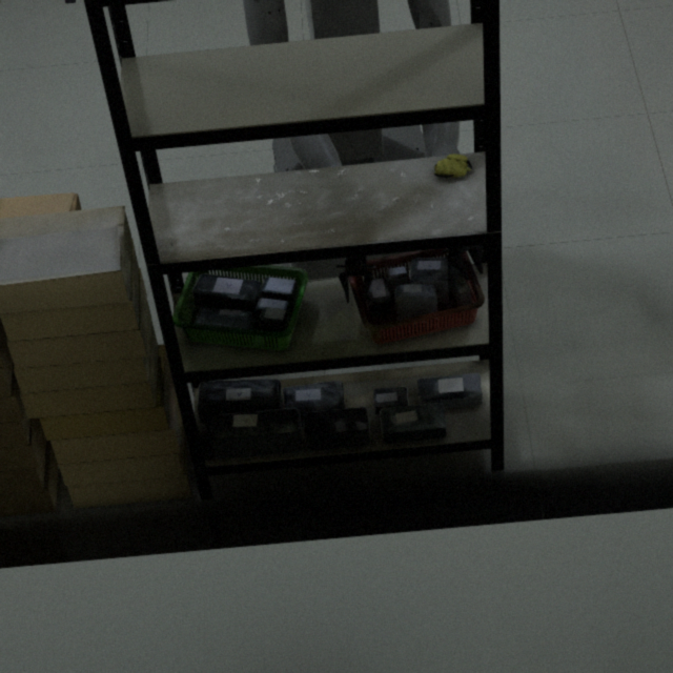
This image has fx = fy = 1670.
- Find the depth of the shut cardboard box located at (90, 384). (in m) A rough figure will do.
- The shut cardboard box located at (90, 384) is at a depth of 4.5 m.
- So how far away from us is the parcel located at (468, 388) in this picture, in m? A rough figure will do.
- Seen from the camera, the parcel located at (468, 388) lies at a depth of 4.9 m.
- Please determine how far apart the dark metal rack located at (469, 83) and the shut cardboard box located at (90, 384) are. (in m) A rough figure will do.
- Measured in 3D, the distance from the dark metal rack located at (469, 83) to the shut cardboard box located at (90, 384) is 1.4 m.
